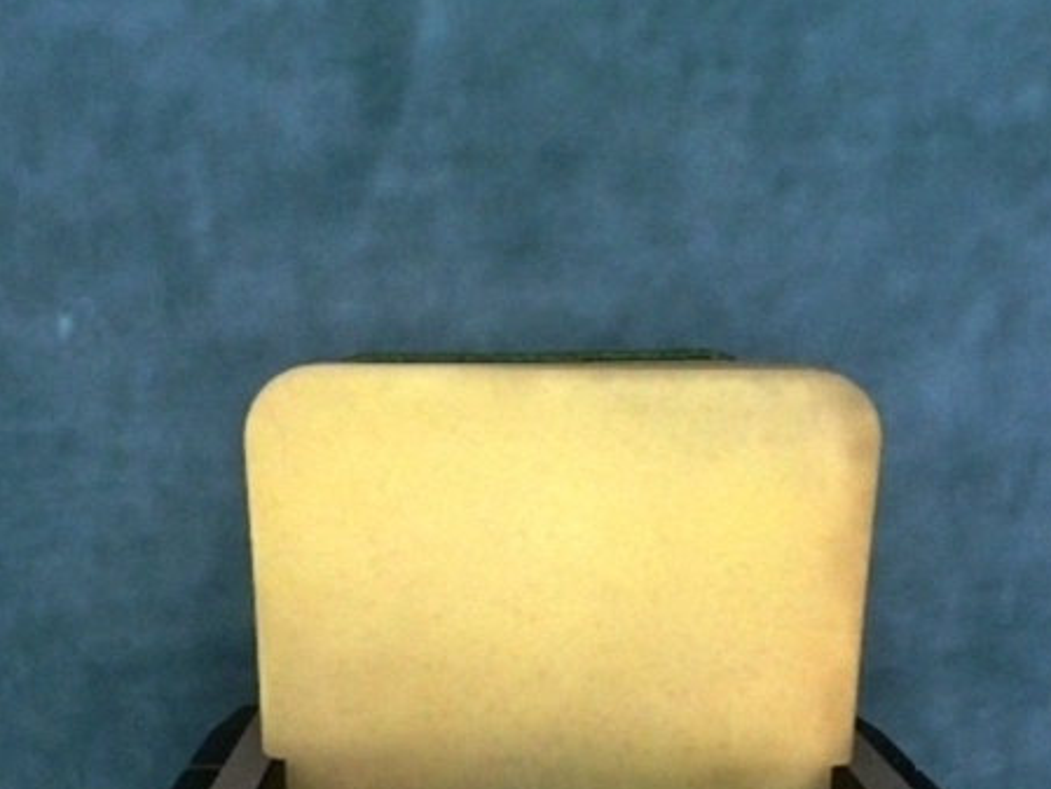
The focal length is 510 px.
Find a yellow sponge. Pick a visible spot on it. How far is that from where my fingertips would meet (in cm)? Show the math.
Where the fingertips would meet: at (537, 725), depth ≈ 7.9 cm
Yellow sponge: at (434, 560), depth ≈ 5.6 cm
Ahead = object depth - fingertip depth = 5.6 - 7.9 = -2.3 cm
Right of the fingertips ≈ -1.4 cm
Down from the fingertips ≈ -3.3 cm
Straight-line distance = sqrt(ahead^2 + right^2 + down^2) = sqrt((-2.3)^2 + (-1.4)^2 + (-3.3)^2) = 4.3 cm
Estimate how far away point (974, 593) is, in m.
0.086
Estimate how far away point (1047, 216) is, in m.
0.081
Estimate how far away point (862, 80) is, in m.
0.080
